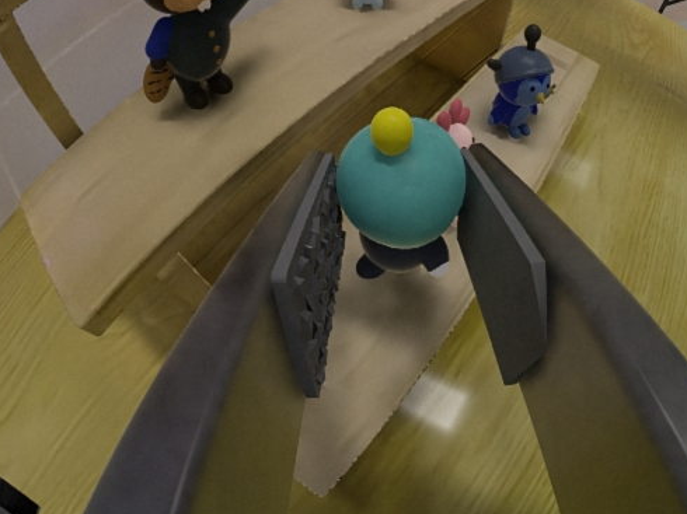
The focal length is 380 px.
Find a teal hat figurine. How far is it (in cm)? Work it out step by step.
Location: (414, 210)
Edges: (338, 193), (464, 193)
Span in pixels = 464 - 338 = 126 px
True span ≈ 2.6 cm
Distance from the camera = focal length × true span / span in pixels = 380 × 2.6 / 126 = 7.8 cm
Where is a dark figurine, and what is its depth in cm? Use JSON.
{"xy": [187, 44], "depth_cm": 8.5}
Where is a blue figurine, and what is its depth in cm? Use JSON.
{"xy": [520, 81], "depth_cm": 15.3}
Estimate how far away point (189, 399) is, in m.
0.03
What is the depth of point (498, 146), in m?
0.18
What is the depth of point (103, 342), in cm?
15.7
